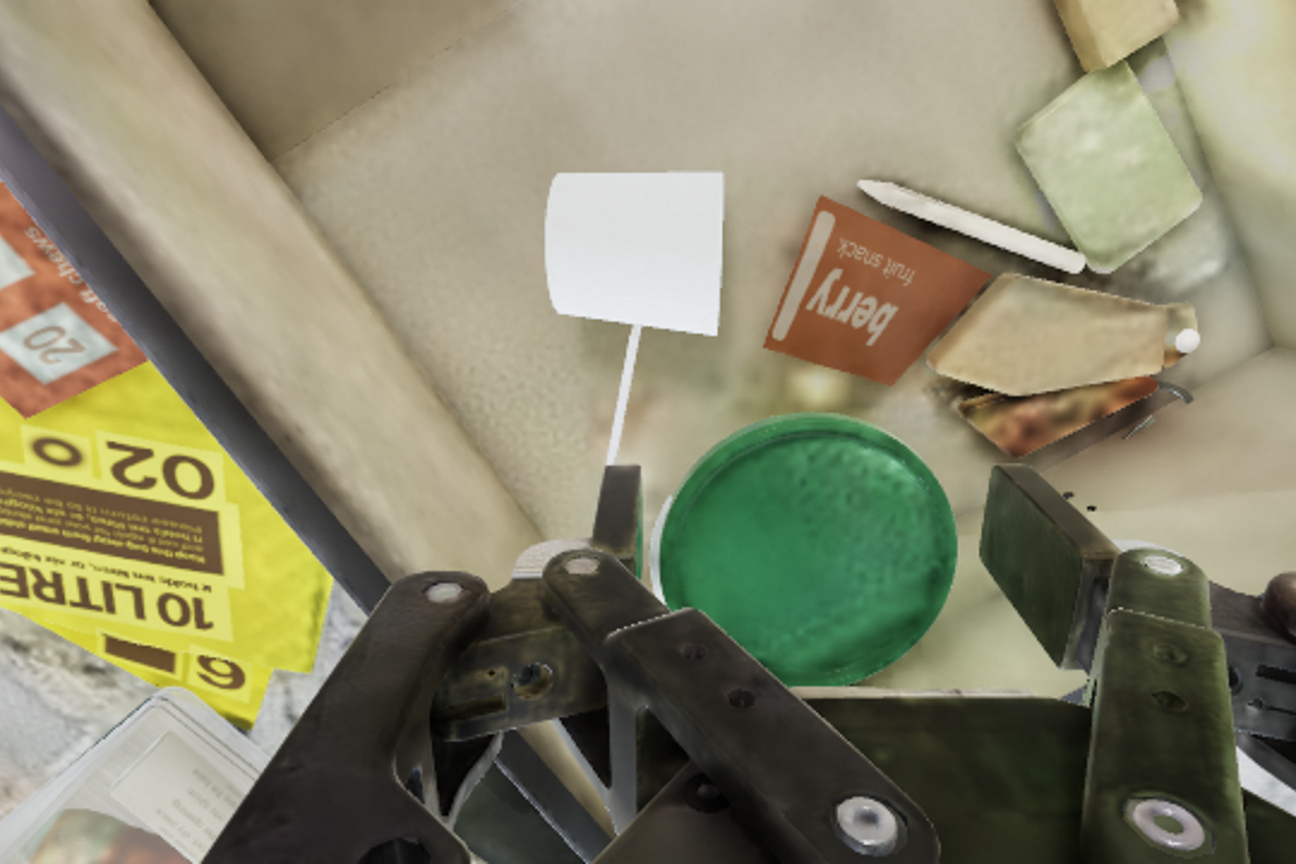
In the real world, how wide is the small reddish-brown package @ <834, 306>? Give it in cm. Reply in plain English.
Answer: The true width of the small reddish-brown package @ <834, 306> is 5.6 centimeters.
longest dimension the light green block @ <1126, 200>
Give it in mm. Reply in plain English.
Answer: At full length, the light green block @ <1126, 200> measures close to 59 millimeters.
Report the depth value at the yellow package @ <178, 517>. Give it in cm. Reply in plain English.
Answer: The camera sees the yellow package @ <178, 517> at a depth of 30.6 centimeters.
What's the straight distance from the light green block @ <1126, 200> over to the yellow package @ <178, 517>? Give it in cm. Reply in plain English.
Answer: distance from the light green block @ <1126, 200> to the yellow package @ <178, 517> is roughly 35.0 centimeters
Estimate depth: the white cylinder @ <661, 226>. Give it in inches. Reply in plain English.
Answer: The white cylinder @ <661, 226> appears at a camera distance of 9.2 inches.
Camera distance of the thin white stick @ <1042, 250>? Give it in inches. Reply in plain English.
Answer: Along the camera's viewing axis, the thin white stick @ <1042, 250> is 10.7 inches out.
